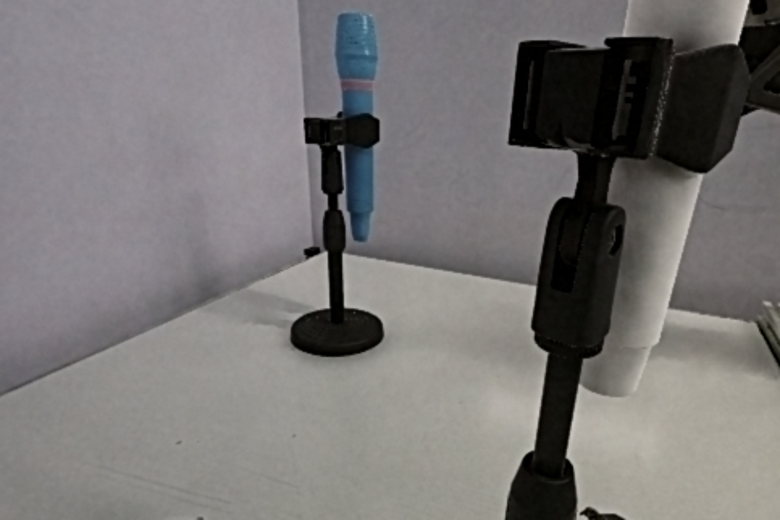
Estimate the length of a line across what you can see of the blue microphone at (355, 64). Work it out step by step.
Actual span ≈ 4.2 cm
Endpoints: (335, 64), (377, 64)
Span in pixels = 377 - 335 = 42 px
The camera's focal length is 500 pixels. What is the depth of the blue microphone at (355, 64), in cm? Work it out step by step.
Depth = focal length · actual span / span in pixels = 500 · 4.2 / 42 = 50.0 cm
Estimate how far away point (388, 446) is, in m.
0.419
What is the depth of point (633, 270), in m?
0.169
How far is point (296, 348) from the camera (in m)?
0.568
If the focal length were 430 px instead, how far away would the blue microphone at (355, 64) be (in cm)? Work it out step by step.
Depth = focal length · actual span / span in pixels = 430 · 4.2 / 42 = 43.0 cm
